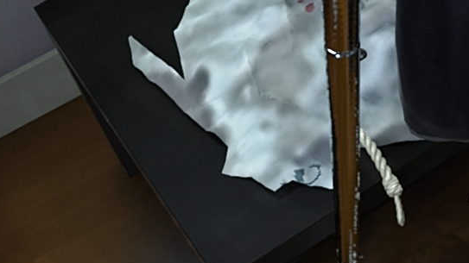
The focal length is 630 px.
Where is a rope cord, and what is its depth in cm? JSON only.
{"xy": [394, 190], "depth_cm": 64.8}
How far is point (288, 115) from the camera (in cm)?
70.4
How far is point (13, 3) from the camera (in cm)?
124.7
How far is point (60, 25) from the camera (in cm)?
93.9
